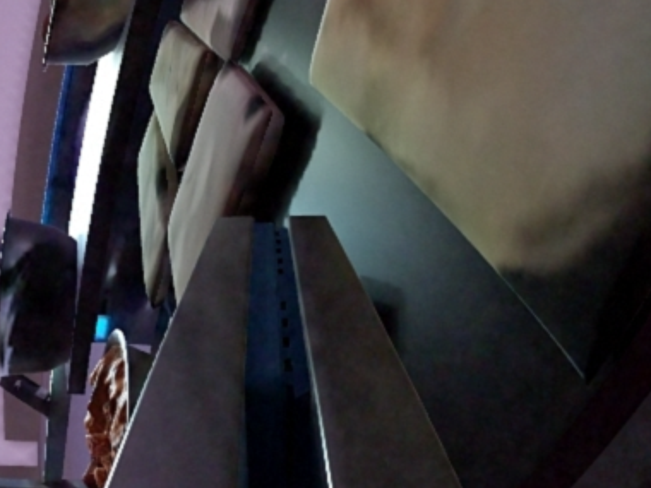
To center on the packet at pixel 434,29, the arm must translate right.
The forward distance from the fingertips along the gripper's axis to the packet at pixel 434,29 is 7.7 cm.
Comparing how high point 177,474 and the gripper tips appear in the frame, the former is lower.
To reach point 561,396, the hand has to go right.
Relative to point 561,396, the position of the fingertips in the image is higher.
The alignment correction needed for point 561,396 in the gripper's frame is 6.7 cm right and 3.3 cm down.
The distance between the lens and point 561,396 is 11.8 cm.
